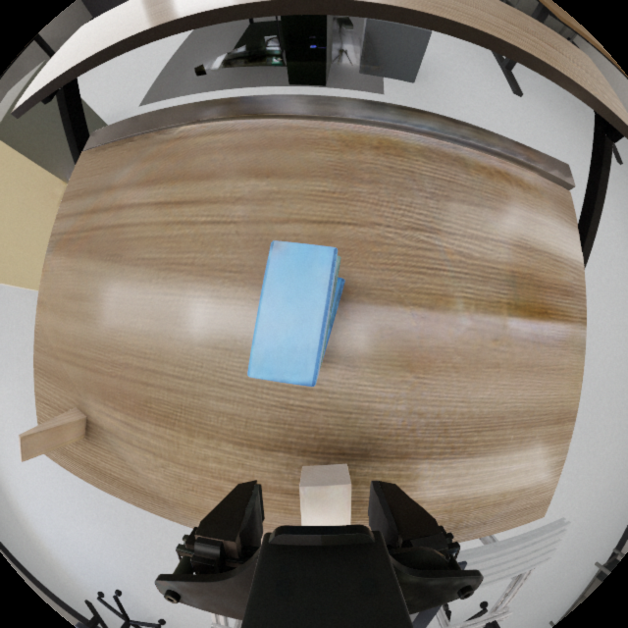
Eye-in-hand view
**Question:** Quick one: the blue rectangular block at (299, 325) nearer the lens than pixel (550, 316)?
**Answer:** Yes.

**Question:** Find the distance between pixel (506, 213) and the blue rectangular block at (299, 325). Round it. Write numbers in words.
**Answer:** Nine inches.

**Question:** what is distance between pixel (550, 316) and pixel (76, 402)
Round it. Write numbers in words.
**Answer:** Nineteen inches.

